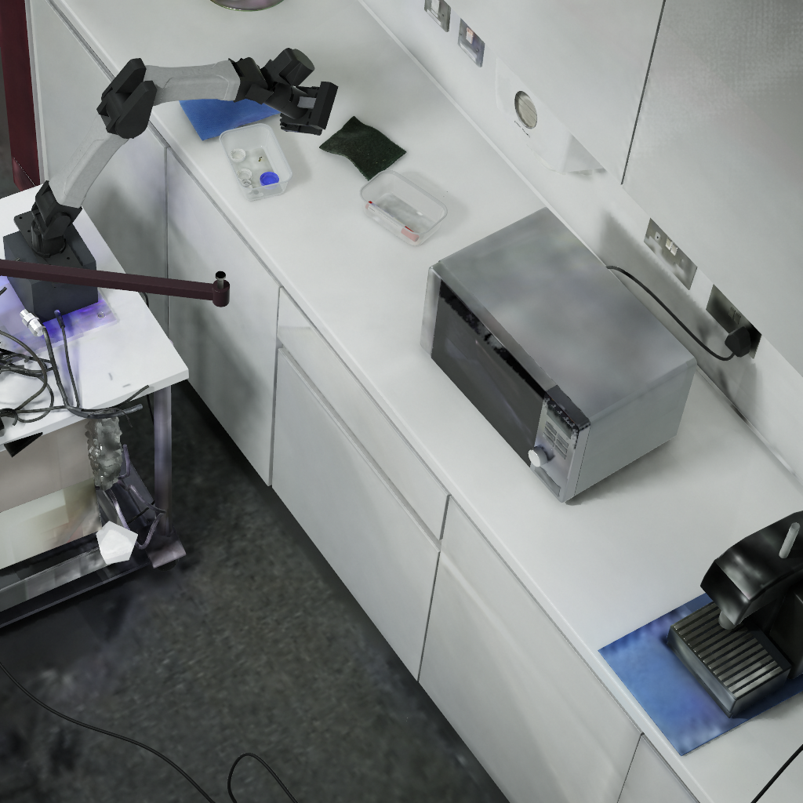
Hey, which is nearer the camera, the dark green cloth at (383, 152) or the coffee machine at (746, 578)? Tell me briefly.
The coffee machine is closer.
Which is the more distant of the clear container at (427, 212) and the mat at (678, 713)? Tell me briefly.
The clear container, by depth.
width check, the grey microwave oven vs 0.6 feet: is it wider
Yes
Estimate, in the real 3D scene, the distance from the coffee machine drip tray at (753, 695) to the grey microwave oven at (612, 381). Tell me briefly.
Around 2.0 feet.
